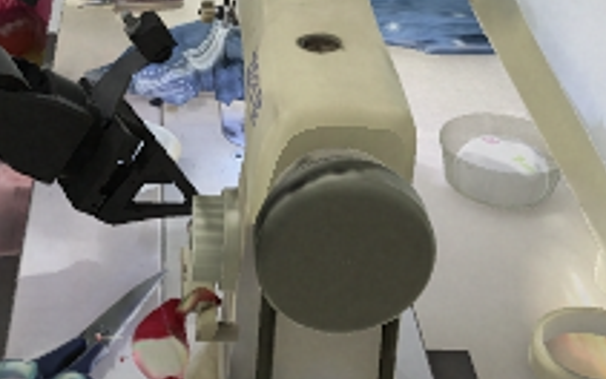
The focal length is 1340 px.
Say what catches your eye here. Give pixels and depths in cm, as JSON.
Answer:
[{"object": "handwheel", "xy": [348, 248], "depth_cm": 70.3}]

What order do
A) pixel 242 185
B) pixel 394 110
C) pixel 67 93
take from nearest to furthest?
pixel 394 110
pixel 242 185
pixel 67 93

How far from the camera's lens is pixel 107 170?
0.907 metres

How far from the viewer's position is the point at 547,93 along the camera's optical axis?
0.955 m

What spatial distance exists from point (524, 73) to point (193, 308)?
303mm

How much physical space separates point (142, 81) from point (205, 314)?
46.2 cm

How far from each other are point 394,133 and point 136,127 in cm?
24.9

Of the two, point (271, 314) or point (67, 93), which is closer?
point (271, 314)

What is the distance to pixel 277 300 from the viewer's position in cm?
71.6

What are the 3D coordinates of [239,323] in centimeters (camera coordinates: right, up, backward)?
(-3.8, -7.9, -80.4)

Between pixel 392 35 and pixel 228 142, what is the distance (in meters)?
0.296

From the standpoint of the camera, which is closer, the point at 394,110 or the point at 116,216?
the point at 394,110

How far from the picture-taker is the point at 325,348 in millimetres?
814

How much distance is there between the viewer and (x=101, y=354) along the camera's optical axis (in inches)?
34.33

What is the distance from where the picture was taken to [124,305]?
92.6 centimetres

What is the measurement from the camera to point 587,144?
972mm

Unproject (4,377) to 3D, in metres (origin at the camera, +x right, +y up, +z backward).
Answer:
(-0.188, -0.118, -0.848)

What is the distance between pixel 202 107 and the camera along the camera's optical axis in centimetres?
122.1
